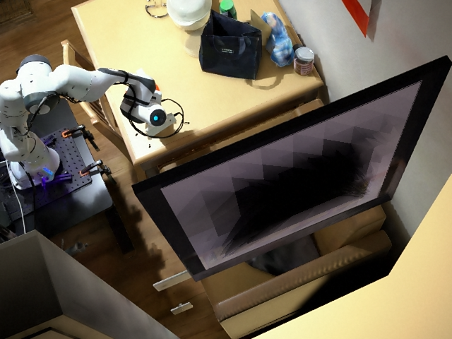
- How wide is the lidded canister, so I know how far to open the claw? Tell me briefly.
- The span of the lidded canister from edge to edge is 0.08 m.
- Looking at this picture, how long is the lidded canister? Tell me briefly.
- The actual length of the lidded canister is close to 0.13 m.
